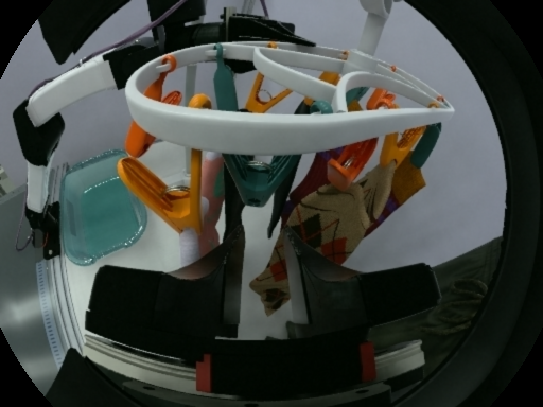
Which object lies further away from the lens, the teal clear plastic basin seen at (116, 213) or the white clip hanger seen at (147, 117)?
The teal clear plastic basin.
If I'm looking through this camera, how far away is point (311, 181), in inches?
12.3 inches.
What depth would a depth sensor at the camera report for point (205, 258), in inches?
3.4 inches.
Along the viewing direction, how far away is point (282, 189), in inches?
12.4 inches.
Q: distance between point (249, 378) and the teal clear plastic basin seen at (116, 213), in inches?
25.3 inches.
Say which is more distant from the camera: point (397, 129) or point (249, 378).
Point (397, 129).
